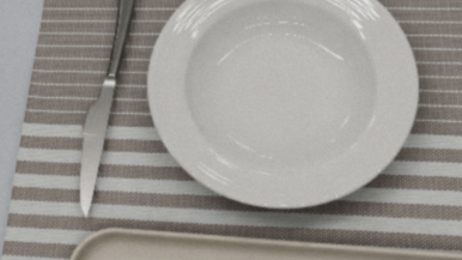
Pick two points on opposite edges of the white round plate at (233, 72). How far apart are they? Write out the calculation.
Actual size: about 21.0 cm
Opposite edges: (147, 86), (418, 86)
Size in the image = 418 - 147 = 271 px
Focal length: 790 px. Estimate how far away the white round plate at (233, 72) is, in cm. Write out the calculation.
Depth = focal length * actual size / size in the image = 790 * 21.0 / 271 = 61.2 cm
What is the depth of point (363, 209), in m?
0.608
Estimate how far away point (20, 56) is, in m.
0.718
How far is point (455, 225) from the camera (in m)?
0.591
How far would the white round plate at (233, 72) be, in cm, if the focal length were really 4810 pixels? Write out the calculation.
Depth = focal length * actual size / size in the image = 4810 * 21.0 / 271 = 372.7 cm
